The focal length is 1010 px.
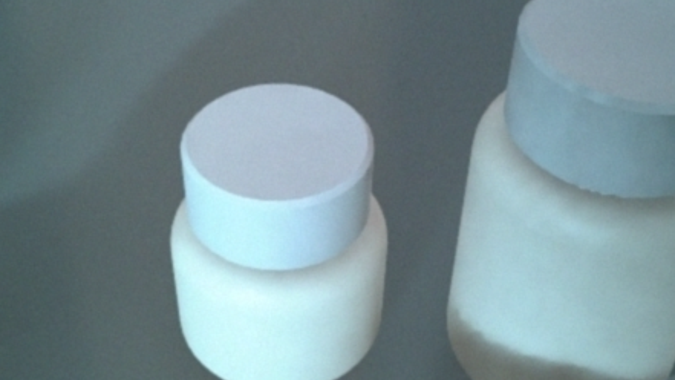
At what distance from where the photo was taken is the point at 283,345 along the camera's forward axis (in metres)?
0.167

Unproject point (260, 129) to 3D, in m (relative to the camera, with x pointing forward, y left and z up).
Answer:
(0.163, 0.012, 0.010)

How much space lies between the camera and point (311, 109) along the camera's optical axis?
0.548 feet

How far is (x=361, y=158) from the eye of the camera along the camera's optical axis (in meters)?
0.158

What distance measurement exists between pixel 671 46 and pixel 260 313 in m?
0.074

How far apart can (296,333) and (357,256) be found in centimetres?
1.6

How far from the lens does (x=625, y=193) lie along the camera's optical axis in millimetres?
141

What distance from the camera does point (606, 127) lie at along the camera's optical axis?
0.443ft

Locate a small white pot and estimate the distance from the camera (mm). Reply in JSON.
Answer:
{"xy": [302, 222], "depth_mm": 153}

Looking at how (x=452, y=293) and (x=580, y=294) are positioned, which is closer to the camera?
(x=580, y=294)

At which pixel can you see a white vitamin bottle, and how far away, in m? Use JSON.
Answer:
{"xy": [544, 275], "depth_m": 0.152}

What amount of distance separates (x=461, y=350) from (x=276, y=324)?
0.037 meters

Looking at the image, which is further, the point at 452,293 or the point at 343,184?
the point at 452,293

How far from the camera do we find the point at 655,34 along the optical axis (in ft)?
0.471

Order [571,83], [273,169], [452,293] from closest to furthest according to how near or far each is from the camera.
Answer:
1. [571,83]
2. [273,169]
3. [452,293]

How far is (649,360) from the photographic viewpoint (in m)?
0.164

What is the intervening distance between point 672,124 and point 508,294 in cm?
4.0

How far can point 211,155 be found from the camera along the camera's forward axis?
0.158 meters

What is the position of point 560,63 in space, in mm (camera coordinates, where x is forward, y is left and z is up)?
(138, -30, 17)
